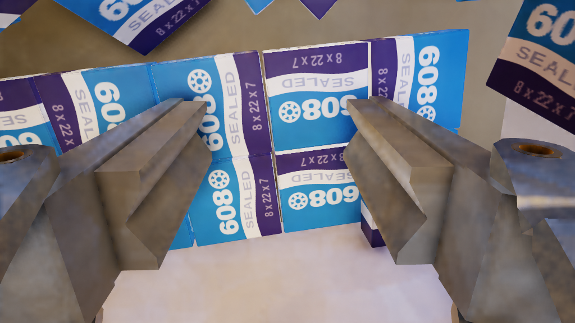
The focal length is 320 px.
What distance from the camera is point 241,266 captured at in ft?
0.398

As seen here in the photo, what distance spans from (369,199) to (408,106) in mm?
54

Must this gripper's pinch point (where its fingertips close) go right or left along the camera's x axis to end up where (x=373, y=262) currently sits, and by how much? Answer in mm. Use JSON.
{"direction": "right", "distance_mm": 35}

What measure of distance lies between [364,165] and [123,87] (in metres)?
0.081

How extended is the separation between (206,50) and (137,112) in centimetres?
3.3

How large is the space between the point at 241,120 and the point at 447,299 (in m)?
0.088

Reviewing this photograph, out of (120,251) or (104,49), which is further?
(104,49)

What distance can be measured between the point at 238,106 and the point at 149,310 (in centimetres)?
7.5

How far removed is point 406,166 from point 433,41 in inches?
2.93

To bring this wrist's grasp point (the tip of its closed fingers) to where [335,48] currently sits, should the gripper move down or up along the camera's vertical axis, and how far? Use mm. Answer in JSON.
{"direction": "up", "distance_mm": 27}

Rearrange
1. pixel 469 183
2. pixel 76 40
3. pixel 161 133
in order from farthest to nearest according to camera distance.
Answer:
1. pixel 76 40
2. pixel 161 133
3. pixel 469 183

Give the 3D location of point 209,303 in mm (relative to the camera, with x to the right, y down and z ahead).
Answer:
(-26, 47, 106)

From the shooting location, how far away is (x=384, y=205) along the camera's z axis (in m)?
0.073

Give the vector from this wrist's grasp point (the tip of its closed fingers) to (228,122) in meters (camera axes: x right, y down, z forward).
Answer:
(-0.017, -0.003, 0.002)

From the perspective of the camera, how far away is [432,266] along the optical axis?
11.2 cm

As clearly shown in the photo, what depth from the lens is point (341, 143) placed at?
0.124m

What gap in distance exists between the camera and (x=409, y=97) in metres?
0.117

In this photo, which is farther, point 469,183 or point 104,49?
point 104,49

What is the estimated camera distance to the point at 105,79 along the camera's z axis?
103 millimetres

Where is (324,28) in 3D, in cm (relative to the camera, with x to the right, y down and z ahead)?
(1.4, -4.9, 11.8)

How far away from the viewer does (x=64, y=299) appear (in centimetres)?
4.8

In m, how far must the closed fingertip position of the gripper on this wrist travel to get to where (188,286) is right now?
0.065

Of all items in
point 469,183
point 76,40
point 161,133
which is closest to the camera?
point 469,183

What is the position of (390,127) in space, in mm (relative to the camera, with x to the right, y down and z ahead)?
(24, -8, 76)

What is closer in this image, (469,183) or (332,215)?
(469,183)

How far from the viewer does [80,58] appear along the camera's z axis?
0.370ft

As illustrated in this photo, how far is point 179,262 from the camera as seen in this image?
128mm
